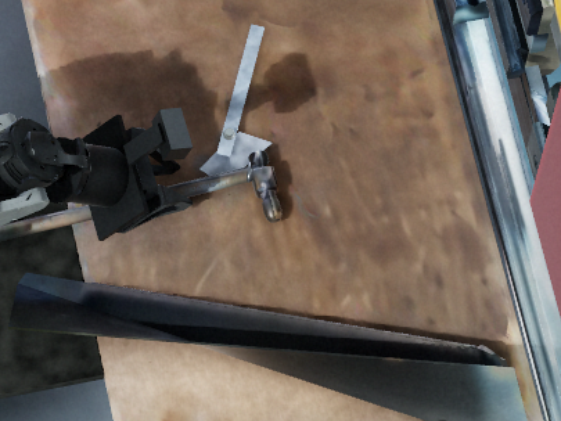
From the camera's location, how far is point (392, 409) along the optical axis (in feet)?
12.237

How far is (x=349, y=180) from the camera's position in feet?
12.536

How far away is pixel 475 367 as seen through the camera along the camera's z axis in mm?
3685

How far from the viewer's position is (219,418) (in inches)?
146.48

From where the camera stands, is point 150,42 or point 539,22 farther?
point 150,42

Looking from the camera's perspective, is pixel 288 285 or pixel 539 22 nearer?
pixel 539 22

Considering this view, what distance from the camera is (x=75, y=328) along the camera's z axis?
3.707 metres

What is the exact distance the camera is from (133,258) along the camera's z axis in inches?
148.79

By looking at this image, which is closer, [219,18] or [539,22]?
[539,22]

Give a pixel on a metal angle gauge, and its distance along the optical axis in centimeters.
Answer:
(226, 161), 381.9 centimeters

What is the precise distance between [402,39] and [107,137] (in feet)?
1.117

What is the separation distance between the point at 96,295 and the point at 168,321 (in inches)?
2.91

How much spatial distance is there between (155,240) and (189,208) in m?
0.046

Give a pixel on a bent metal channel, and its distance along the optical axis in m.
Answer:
[273,341], 3.745 m

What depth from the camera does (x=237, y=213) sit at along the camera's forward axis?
380.2 cm

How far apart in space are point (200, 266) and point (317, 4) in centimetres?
30.4

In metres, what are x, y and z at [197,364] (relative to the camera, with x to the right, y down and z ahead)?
(-0.079, 0.147, 3.740)

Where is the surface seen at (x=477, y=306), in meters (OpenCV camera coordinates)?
(0.189, 0.093, 3.777)

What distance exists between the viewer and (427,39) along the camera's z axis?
388.3 centimetres
